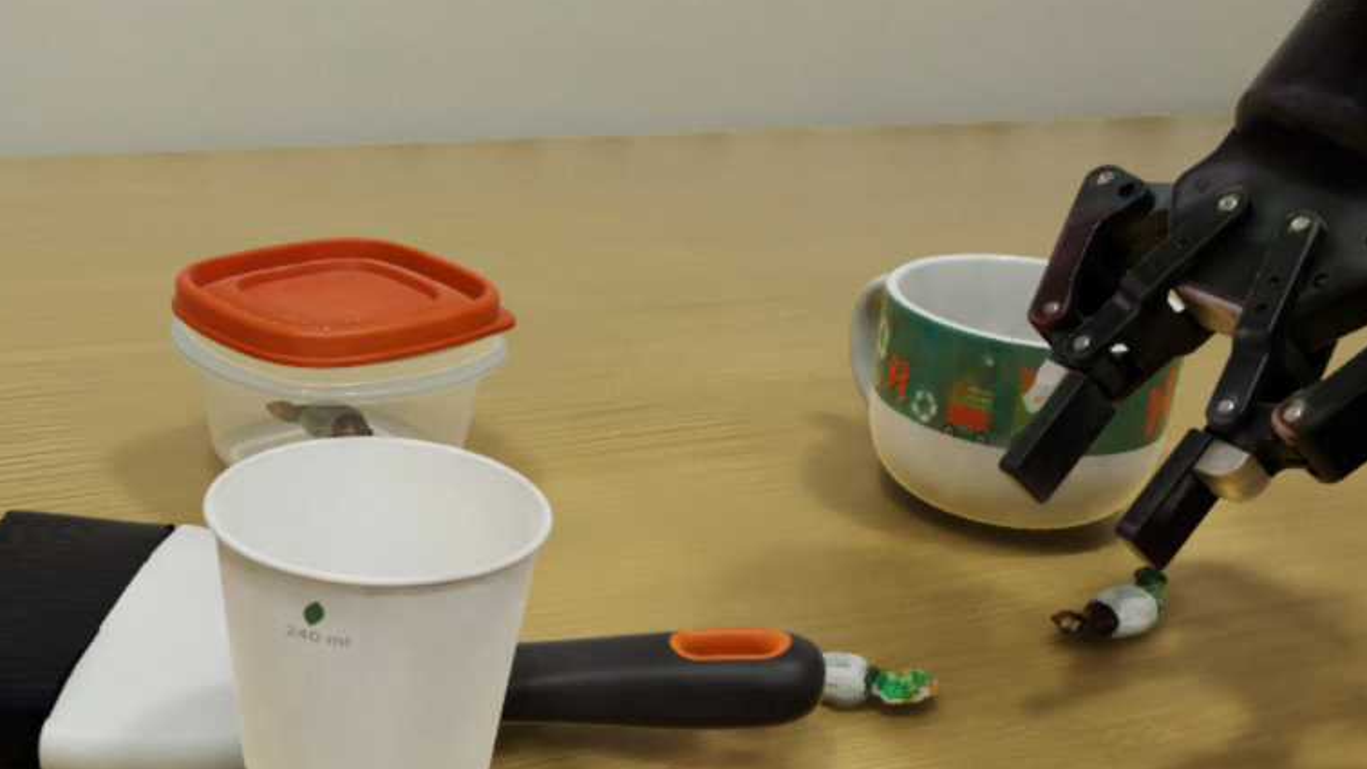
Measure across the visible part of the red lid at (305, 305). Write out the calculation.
Physical size ≈ 12.3 cm
Endpoints: (177, 317), (497, 288)
Size in the image = √((497 − 177)² + (317 − 288)²) = 321 px
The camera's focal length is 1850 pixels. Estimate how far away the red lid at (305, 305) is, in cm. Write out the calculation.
Depth = focal length × physical size ÷ size in the image = 1850 × 12.3 ÷ 321 = 70.9 cm
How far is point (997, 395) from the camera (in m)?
0.703
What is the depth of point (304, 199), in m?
1.126
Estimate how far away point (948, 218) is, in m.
1.185
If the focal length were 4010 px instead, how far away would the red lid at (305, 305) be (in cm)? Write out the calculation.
Depth = focal length × physical size ÷ size in the image = 4010 × 12.3 ÷ 321 = 153.7 cm
